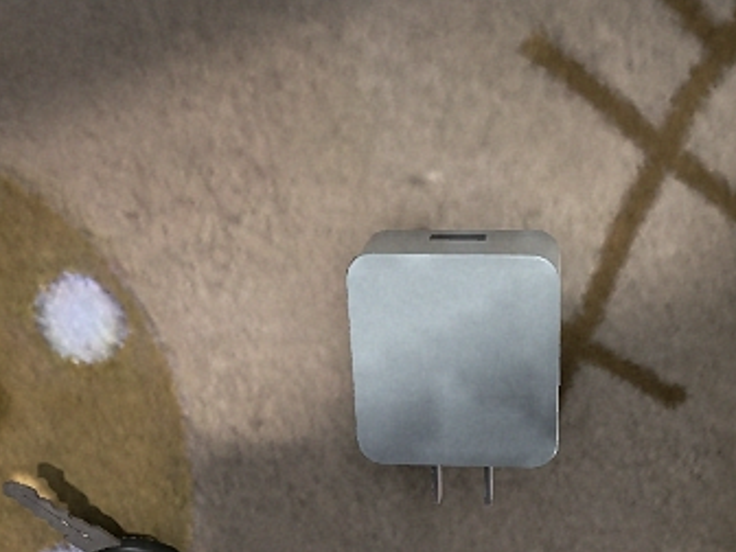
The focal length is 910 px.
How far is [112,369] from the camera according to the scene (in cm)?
24.6

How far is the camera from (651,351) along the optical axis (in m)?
0.219

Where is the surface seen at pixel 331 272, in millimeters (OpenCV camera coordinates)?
(-8, 0, 220)

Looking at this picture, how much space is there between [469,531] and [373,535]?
0.086ft

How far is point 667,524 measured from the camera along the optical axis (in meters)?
0.240

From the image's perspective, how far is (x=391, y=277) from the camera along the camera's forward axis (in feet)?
0.641

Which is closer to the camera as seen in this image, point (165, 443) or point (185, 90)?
point (185, 90)

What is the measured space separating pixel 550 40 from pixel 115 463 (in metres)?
0.158

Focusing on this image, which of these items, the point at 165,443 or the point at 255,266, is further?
the point at 165,443

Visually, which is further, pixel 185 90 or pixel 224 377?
pixel 224 377

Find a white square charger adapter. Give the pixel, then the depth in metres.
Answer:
(450, 347), 0.197 metres

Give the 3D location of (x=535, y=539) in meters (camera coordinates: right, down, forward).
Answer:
(0.047, 0.074, 0.246)

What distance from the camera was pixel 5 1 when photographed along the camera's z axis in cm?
21.7

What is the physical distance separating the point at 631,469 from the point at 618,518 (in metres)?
0.016

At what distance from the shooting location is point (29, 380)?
0.250 metres

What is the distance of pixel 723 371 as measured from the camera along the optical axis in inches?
8.71

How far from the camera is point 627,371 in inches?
8.75

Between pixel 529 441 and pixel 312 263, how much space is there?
0.218ft
